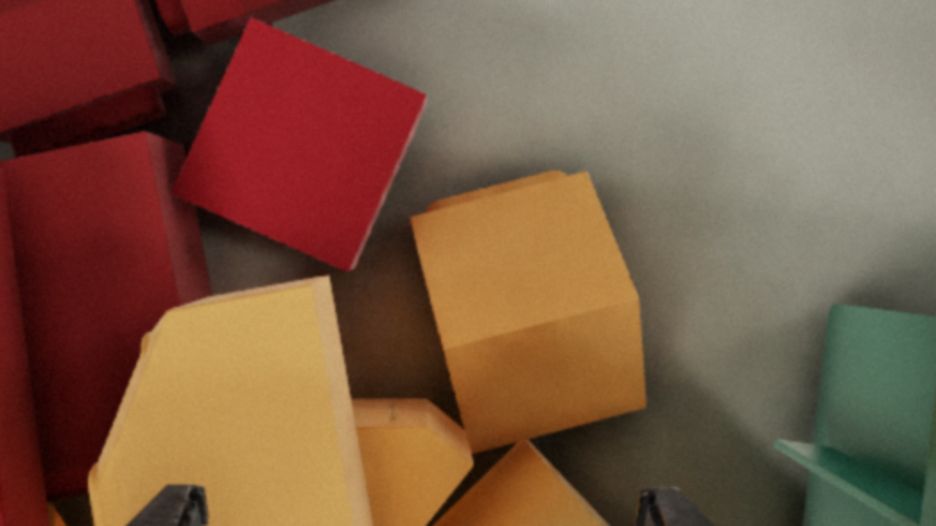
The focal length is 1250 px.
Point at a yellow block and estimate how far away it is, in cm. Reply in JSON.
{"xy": [513, 263], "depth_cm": 20.3}
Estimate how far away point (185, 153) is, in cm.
22.6
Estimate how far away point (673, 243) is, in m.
0.23
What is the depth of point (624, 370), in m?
0.21
